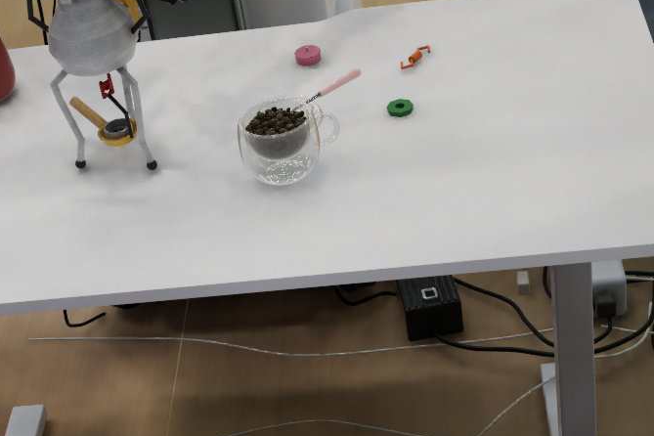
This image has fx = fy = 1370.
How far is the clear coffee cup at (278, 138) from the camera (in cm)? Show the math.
Real size ≈ 10.7 cm
Endpoints: (251, 173), (306, 103)
Size in pixels = √((306 − 251)² + (173 − 103)²) = 89 px
Distance = focal length × real size / size in pixels = 1370 × 10.7 / 89 = 164.7 cm
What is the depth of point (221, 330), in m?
2.627
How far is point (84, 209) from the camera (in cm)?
169.3
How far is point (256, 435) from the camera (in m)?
2.386
